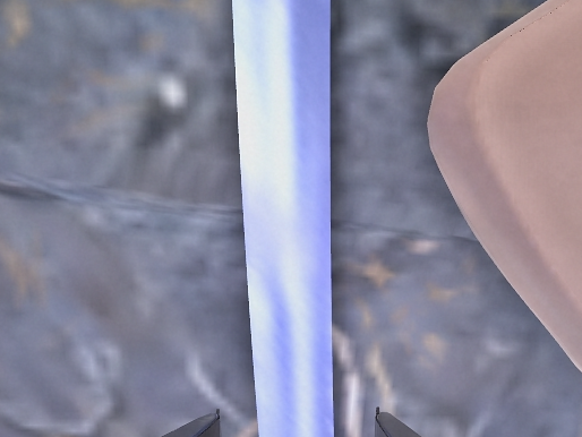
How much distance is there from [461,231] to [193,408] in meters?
0.12

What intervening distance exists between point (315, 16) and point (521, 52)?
6.2 centimetres

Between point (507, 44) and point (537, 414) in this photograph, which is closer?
point (507, 44)

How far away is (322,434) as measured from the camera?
203 millimetres

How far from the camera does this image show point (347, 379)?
205mm

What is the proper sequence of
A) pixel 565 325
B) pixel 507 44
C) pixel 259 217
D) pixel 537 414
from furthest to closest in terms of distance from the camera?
pixel 537 414 → pixel 259 217 → pixel 565 325 → pixel 507 44

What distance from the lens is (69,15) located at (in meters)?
0.17

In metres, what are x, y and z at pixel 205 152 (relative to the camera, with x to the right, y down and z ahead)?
(-0.027, -0.021, 0.182)

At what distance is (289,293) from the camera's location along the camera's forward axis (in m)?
0.18

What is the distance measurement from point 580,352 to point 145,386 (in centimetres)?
14.6

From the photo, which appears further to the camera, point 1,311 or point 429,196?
point 1,311

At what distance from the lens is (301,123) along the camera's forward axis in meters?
0.17

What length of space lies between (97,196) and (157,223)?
0.068 ft

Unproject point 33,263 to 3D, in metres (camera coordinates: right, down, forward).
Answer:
(-0.087, 0.015, 0.198)

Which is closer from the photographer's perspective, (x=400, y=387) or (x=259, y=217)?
(x=259, y=217)

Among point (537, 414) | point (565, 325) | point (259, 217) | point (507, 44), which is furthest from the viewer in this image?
point (537, 414)

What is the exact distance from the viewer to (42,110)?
182mm

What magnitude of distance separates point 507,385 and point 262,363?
0.289 feet

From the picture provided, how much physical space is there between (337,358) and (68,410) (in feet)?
0.34

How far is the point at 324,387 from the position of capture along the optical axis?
0.20 meters

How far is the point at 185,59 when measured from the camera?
173 millimetres

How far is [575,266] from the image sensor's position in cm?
12.0

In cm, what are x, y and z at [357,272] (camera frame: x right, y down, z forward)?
(2.2, 1.8, 19.1)
